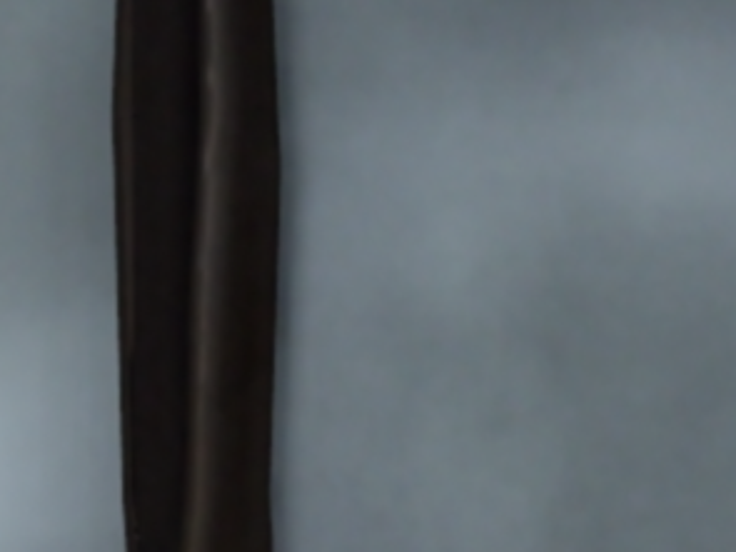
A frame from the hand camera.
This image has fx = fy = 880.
The depth of the point at (285, 308) is 22 centimeters.
The depth of the point at (215, 365) is 18 centimeters.
The depth of the point at (111, 373) is 21 centimeters.
The depth of the point at (674, 138) is 25 centimeters.
The depth of the point at (624, 285) is 24 centimeters.
The depth of the point at (340, 375) is 22 centimeters.
The camera depth at the point at (325, 241) is 23 centimeters.
